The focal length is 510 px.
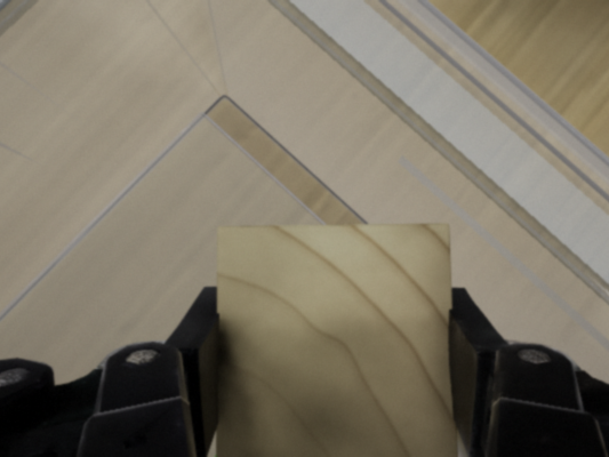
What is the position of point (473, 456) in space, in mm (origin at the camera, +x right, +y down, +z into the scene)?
(31, 42, 93)

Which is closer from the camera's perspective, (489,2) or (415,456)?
(415,456)

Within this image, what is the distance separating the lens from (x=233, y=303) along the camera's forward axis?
10.9cm

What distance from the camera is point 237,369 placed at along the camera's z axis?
0.11 meters

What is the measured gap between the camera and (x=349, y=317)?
0.11 m

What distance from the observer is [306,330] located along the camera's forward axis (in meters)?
0.11

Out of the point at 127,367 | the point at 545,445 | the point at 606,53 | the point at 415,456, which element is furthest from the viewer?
the point at 606,53

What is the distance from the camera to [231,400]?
107 millimetres

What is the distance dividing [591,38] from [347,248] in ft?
0.74

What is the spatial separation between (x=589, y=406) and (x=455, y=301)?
3.9cm

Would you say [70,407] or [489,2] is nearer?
[70,407]

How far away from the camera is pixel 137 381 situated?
0.07 meters

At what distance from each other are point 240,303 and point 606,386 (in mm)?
69

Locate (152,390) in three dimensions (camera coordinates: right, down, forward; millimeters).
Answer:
(-21, 23, 73)

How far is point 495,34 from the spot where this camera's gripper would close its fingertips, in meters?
0.20

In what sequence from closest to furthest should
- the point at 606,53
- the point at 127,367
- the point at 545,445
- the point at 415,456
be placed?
the point at 545,445 < the point at 127,367 < the point at 415,456 < the point at 606,53

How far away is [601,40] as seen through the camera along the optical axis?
0.841ft

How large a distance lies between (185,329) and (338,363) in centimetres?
3.2

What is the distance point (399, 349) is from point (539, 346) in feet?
0.10

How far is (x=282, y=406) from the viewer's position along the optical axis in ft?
0.35

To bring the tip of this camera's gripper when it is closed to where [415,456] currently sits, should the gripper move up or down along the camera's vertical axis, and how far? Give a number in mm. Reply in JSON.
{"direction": "down", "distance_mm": 24}

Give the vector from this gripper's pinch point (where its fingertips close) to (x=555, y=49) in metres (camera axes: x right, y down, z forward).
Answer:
(0.121, -0.115, 0.126)

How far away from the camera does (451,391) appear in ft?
0.35

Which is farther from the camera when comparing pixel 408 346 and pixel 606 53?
pixel 606 53

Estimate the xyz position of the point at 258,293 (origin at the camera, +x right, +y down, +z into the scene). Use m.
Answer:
(-0.010, 0.014, 0.109)

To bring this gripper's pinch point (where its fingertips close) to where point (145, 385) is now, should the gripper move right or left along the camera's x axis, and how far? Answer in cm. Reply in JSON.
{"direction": "left", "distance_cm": 3.0}
